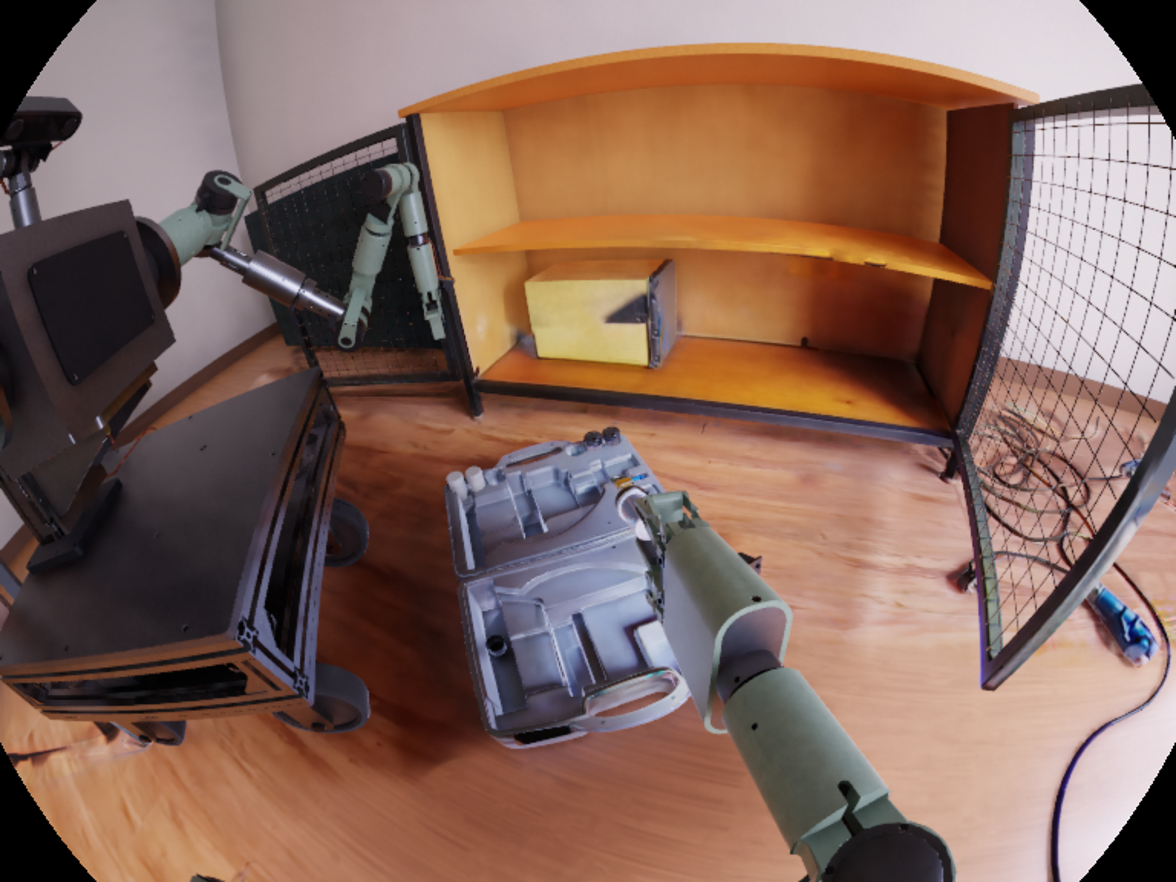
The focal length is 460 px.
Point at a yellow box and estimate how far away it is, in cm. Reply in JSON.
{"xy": [643, 322], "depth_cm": 101.5}
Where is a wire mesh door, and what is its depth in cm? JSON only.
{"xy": [1071, 591], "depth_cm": 22.9}
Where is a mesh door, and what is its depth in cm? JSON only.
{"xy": [403, 132], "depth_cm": 74.7}
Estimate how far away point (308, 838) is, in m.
0.371
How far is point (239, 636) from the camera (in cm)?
27.1
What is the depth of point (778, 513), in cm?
79.8
